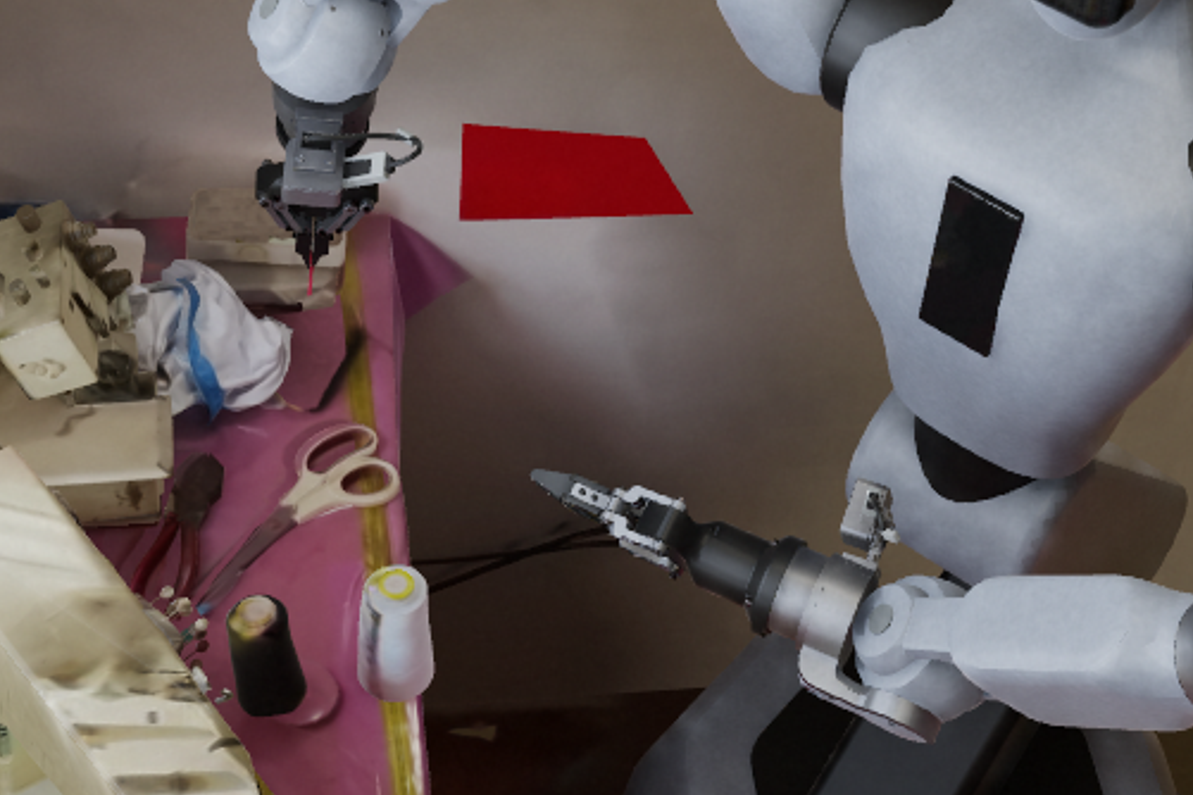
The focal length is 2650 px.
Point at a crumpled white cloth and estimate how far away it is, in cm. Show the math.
Location: (253, 367)
Opposite edges: (202, 264), (224, 409)
Span in pixels = √((224 - 202)² + (409 - 264)²) = 147 px
Actual span ≈ 12.1 cm
Depth = focal length · actual span / span in pixels = 2650 · 12.1 / 147 = 218.1 cm
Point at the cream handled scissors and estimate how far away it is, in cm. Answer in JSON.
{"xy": [301, 510], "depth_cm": 211.1}
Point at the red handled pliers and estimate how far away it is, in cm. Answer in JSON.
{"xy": [191, 477], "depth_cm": 212.4}
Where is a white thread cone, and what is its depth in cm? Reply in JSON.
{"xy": [396, 627], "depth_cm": 193.5}
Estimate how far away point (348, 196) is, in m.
2.018
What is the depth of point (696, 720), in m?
2.570
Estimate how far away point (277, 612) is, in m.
1.917
